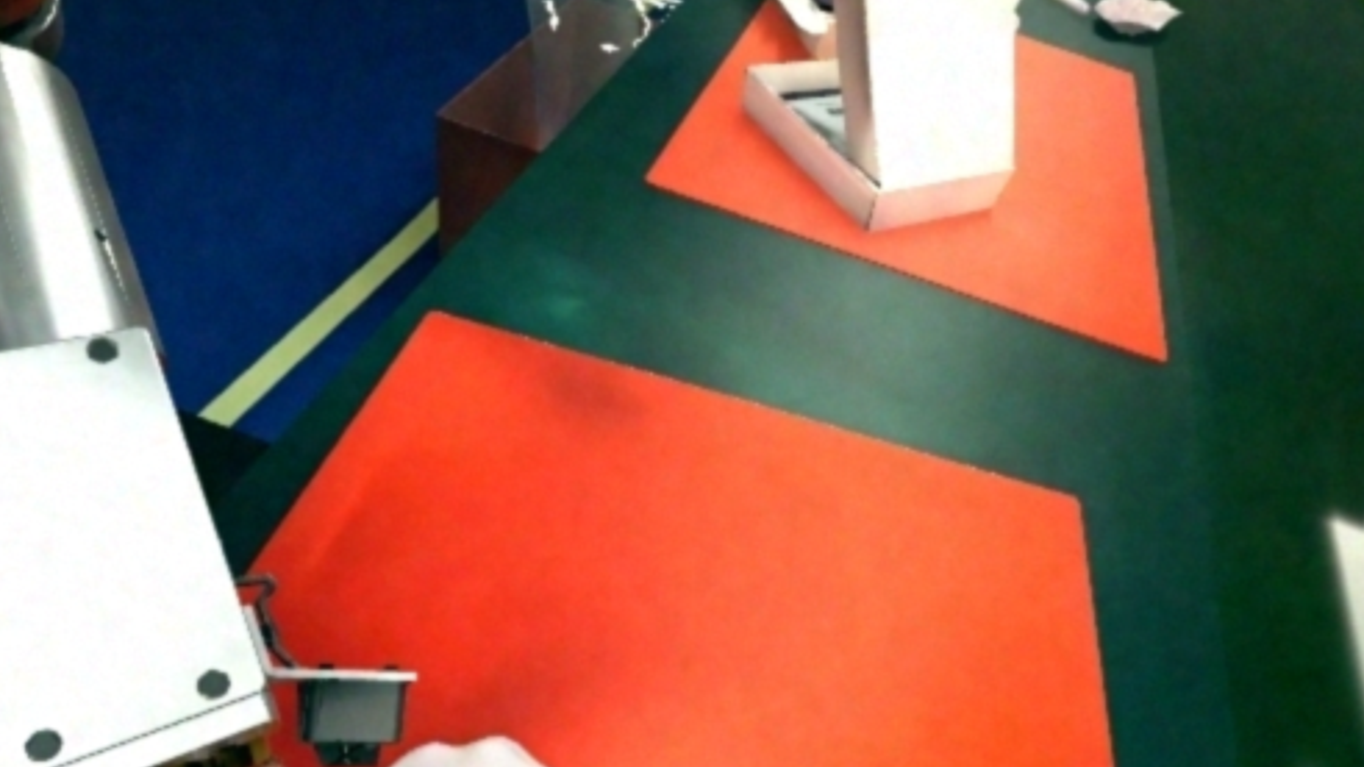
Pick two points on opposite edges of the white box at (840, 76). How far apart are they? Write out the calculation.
Actual size ≈ 19.3 cm
Endpoints: (744, 76), (1013, 76)
Apparent size = 1013 - 744 = 269 px
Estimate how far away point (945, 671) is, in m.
0.401
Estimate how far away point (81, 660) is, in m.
0.159
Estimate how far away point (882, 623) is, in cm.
41.1
